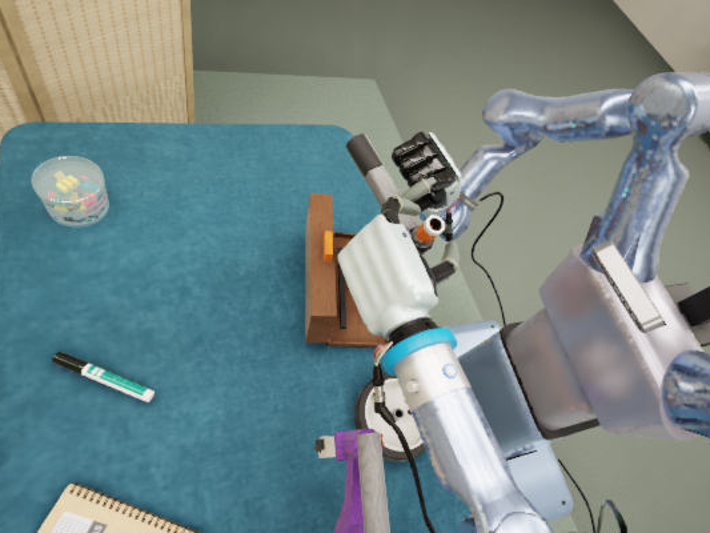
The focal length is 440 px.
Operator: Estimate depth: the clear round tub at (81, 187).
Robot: Close to 73.2 cm.
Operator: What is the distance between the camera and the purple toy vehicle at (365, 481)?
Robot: Somewhere near 41.6 cm.
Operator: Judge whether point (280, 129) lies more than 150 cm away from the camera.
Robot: No
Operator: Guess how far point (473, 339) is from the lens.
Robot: I'd say 150.4 cm.
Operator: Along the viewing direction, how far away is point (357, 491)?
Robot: Maybe 45.3 cm.
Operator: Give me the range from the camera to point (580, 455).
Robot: Somewhere near 168.6 cm.
